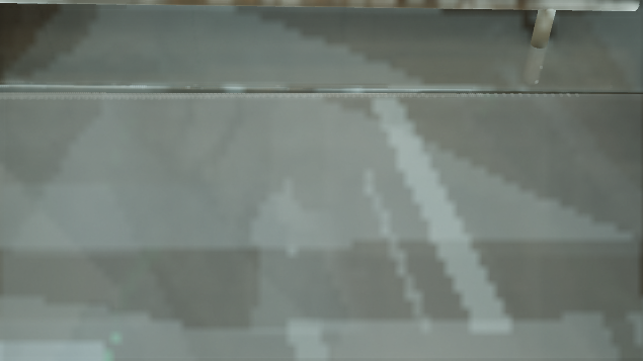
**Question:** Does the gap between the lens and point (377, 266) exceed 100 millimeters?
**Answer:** Yes.

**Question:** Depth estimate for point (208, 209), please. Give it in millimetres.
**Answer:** 297 millimeters.

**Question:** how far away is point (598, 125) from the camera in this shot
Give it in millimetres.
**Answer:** 338 millimeters.

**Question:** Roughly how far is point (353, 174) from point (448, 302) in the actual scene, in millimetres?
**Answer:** 74 millimeters.

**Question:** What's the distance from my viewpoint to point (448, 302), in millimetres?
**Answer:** 262 millimeters.

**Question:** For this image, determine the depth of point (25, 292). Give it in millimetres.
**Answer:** 265 millimeters.

